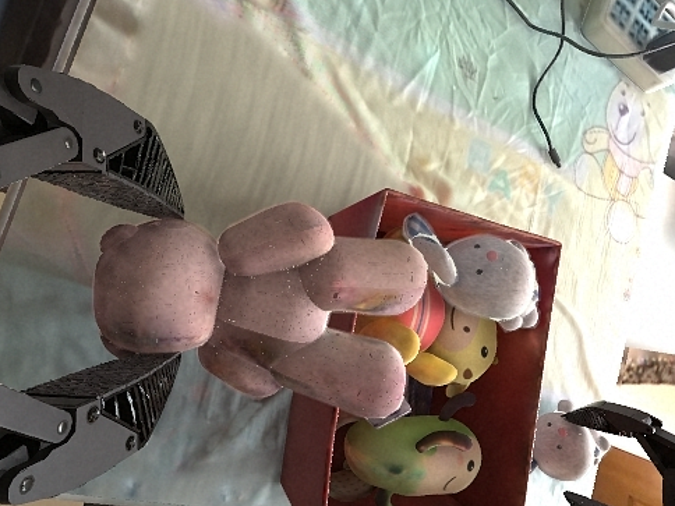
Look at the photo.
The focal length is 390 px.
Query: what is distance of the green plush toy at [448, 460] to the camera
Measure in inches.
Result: 13.2 in.
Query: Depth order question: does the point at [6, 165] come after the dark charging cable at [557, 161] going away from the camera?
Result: No.
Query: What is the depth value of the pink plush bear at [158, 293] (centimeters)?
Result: 15.8 cm.
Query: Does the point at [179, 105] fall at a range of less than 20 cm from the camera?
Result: No.
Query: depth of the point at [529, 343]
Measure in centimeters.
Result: 37.1 cm.
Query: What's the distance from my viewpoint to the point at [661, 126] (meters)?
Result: 0.623 m.
